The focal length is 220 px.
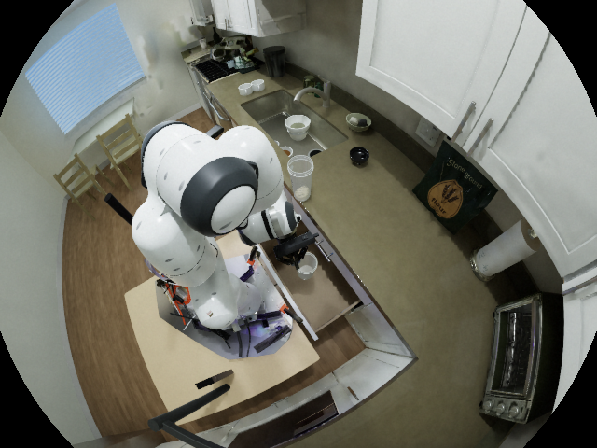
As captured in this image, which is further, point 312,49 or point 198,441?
point 312,49

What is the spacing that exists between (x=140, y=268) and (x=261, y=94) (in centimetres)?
190.6

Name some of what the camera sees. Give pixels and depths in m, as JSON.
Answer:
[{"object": "dark container", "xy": [277, 57], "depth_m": 1.295}, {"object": "white paper towel roll", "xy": [514, 244], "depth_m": 0.488}]

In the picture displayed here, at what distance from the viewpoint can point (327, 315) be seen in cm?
111.5

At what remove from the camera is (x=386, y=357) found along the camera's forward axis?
84.7 centimetres

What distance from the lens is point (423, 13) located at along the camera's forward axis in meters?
0.28

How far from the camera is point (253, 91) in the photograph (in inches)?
53.84

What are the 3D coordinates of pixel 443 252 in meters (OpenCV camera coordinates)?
(0.595, 0.117, 0.754)

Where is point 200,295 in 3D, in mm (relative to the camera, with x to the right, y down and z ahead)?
(-221, 160, 438)

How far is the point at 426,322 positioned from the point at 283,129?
1.43 m

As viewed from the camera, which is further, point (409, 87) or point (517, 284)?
point (517, 284)

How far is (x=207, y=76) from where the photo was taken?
1616mm

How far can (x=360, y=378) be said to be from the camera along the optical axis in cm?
82.3

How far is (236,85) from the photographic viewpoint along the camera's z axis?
4.761 ft

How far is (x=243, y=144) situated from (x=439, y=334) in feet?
2.78

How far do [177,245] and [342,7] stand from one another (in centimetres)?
126.9

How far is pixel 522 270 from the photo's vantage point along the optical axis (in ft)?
1.91

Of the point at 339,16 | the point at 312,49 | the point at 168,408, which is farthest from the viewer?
the point at 312,49
